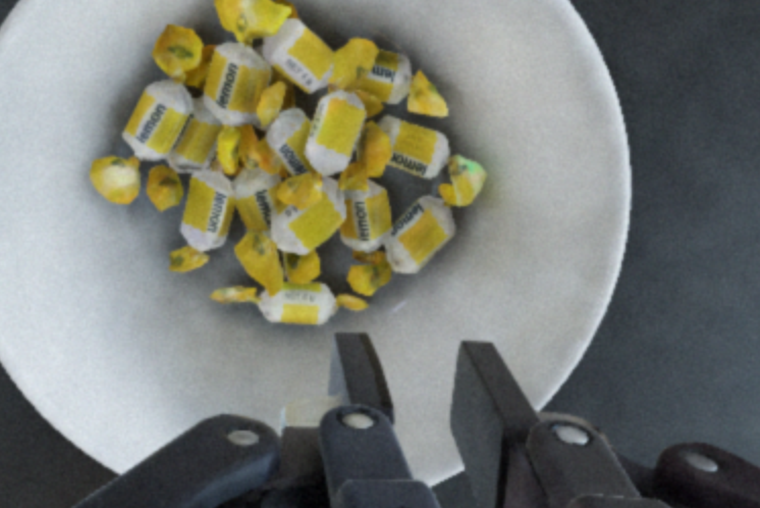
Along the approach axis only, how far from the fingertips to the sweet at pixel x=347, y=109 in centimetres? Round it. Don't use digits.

seven centimetres

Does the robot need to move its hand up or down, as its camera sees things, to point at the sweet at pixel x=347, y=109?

up

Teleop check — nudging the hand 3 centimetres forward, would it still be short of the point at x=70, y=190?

yes

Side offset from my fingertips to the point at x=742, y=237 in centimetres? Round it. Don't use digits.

right: thirteen centimetres

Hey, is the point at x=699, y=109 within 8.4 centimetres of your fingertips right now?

no

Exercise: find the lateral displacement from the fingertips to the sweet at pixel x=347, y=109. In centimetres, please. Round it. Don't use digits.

left: one centimetre

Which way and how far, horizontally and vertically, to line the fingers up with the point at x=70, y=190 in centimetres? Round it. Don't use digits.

left: nine centimetres, up: three centimetres

